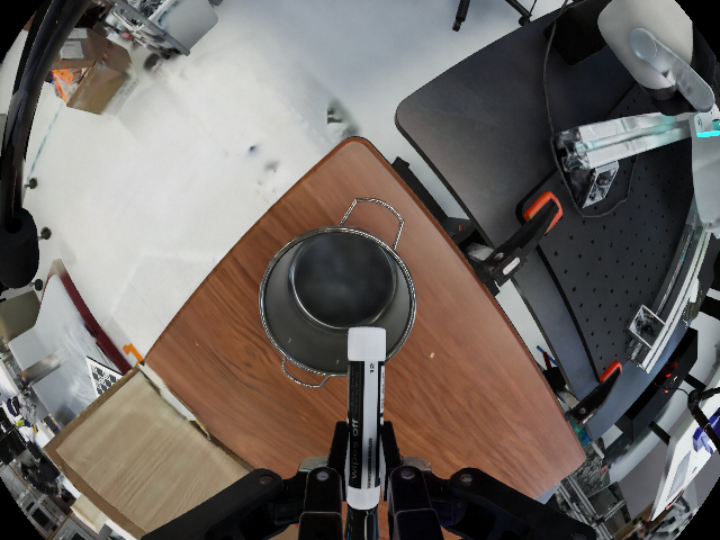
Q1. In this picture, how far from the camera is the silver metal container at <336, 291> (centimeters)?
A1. Estimated at 23.3 centimetres.

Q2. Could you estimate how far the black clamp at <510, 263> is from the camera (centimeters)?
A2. 20.6 centimetres.

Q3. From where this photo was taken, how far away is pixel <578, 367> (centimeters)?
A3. The camera is 28.1 centimetres from pixel <578, 367>.

